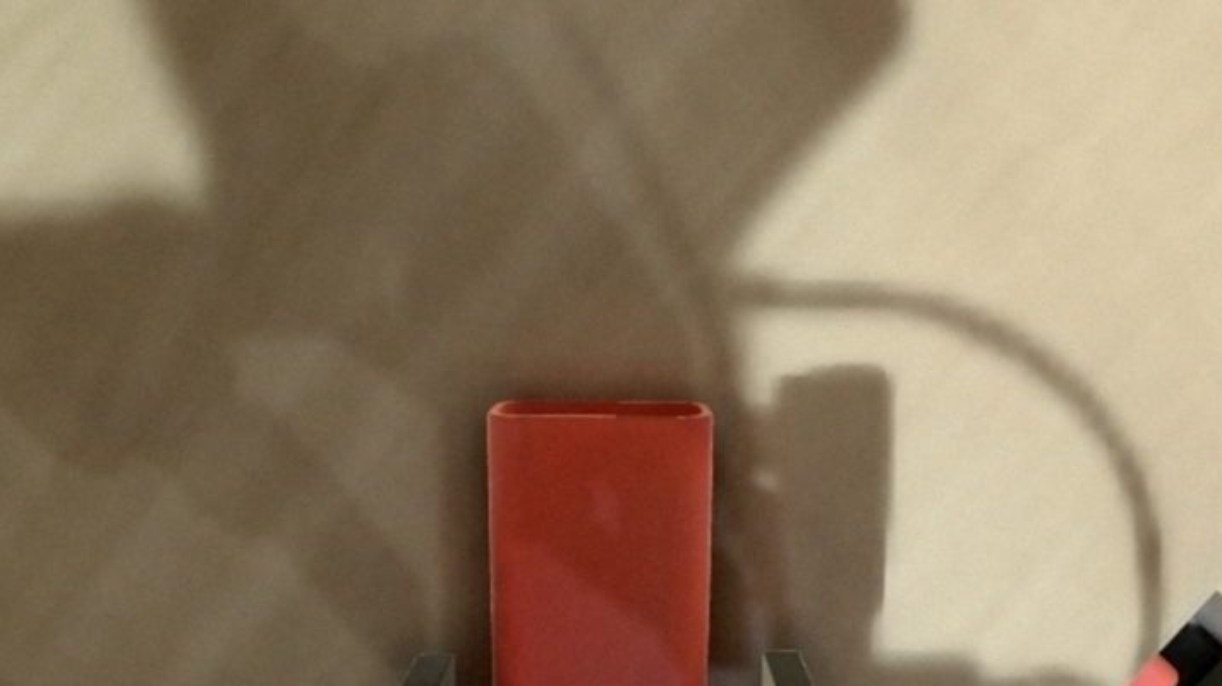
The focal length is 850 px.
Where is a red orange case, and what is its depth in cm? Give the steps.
Pixel: (623, 664)
Edge pixels: (492, 644), (707, 644)
Size in pixels = 707 − 492 = 215 px
Real size ≈ 4.1 cm
Depth = focal length × real size ÷ size in pixels = 850 × 4.1 ÷ 215 = 16.2 cm
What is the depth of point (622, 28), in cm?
17.2
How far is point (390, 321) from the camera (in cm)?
17.7
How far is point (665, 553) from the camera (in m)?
0.160
